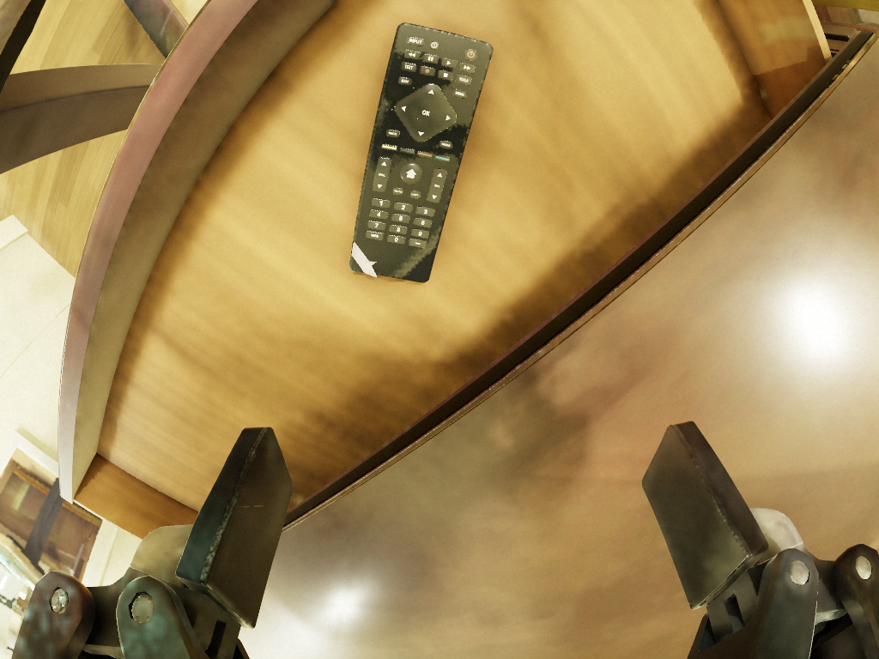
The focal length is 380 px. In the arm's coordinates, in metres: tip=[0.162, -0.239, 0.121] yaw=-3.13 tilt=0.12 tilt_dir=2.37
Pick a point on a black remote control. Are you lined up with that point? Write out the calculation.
Black remote control: pixel (413, 100)
Going straight down, the gripper lands at: (427, 210)
Error right in the image ~ -0.007 m
Error up in the image ~ 0.068 m
Image right, in the arm's axes = (cos(yaw), sin(yaw)) = (cos(-3.13), sin(-3.13)) = (-1.000, -0.012)
Image up, in the arm's axes = (-sin(yaw), cos(yaw)) = (0.012, -1.000)
Move = error right * image right + error up * image up = -0.007 * (-1.000, -0.012) + 0.068 * (0.012, -1.000) = (0.008, -0.068) m
New position = tip + move = (0.162, -0.239) + (0.008, -0.068) = (0.170, -0.307) m
Length of the move = sqrt(0.008**2 + (-0.068)**2) = 0.068 m
Lined up (within 0.02 m)? 0.068 >= 0.02, so no
